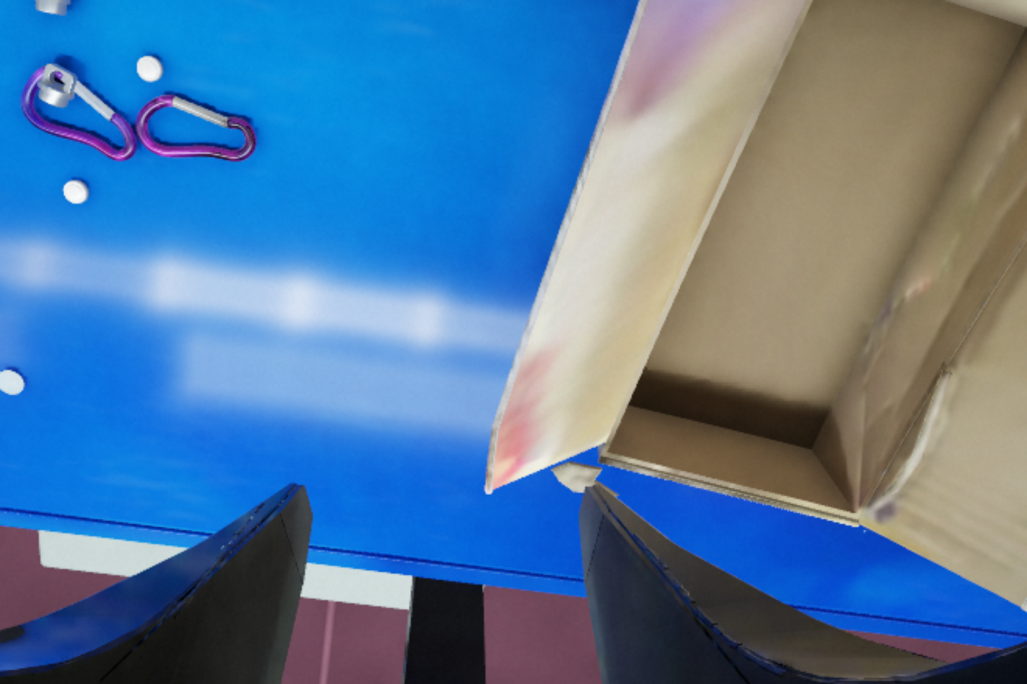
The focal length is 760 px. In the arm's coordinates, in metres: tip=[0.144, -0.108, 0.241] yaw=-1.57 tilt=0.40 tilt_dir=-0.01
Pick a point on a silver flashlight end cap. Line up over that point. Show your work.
Silver flashlight end cap: pixel (59, 98)
Spot straight below the gripper: (456, 237)
Error right in the picture ≈ -0.152 m
Error up in the picture ≈ 0.056 m
Picture right, in the arm's axes = (cos(yaw), sin(yaw)) = (cos(-1.57), sin(-1.57)) = (0.001, -1.000)
Picture up, in the arm's axes = (-sin(yaw), cos(yaw)) = (1.000, 0.001)
Move = error right · picture right + error up · picture up = -0.152 · (0.001, -1.000) + 0.056 · (1.000, 0.001) = (0.056, 0.152) m
Goal = tip + move = (0.144, -0.108) + (0.056, 0.152) = (0.200, 0.044) m
Distance to move = √(0.056² + 0.152²) = 0.162 m
Lined up to begin with (within 0.02 m)? 0.162 ≥ 0.02, so no
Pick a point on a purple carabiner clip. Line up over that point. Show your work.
Purple carabiner clip: pixel (165, 103)
Spot straight below the gripper: (456, 237)
Error right in the picture ≈ -0.114 m
Error up in the picture ≈ 0.054 m
Picture right, in the arm's axes = (cos(yaw), sin(yaw)) = (cos(-1.57), sin(-1.57)) = (0.001, -1.000)
Picture up, in the arm's axes = (-sin(yaw), cos(yaw)) = (1.000, 0.001)
Move = error right · picture right + error up · picture up = -0.114 · (0.001, -1.000) + 0.054 · (1.000, 0.001) = (0.054, 0.114) m
Goal = tip + move = (0.144, -0.108) + (0.054, 0.114) = (0.198, 0.006) m
Distance to move = √(0.054² + 0.114²) = 0.126 m
Lined up to begin with (within 0.02 m)? 0.126 ≥ 0.02, so no
